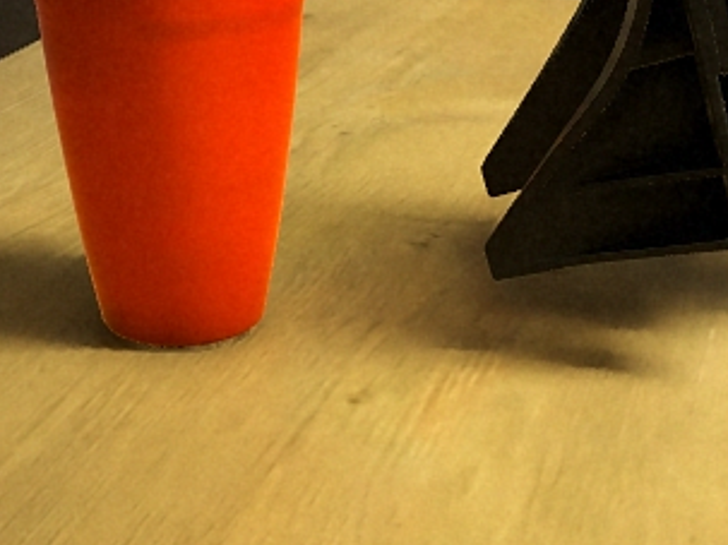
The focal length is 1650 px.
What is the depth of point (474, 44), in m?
0.864
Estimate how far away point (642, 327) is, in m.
0.534
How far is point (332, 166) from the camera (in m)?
0.671
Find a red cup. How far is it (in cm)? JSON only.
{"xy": [154, 78], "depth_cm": 45.9}
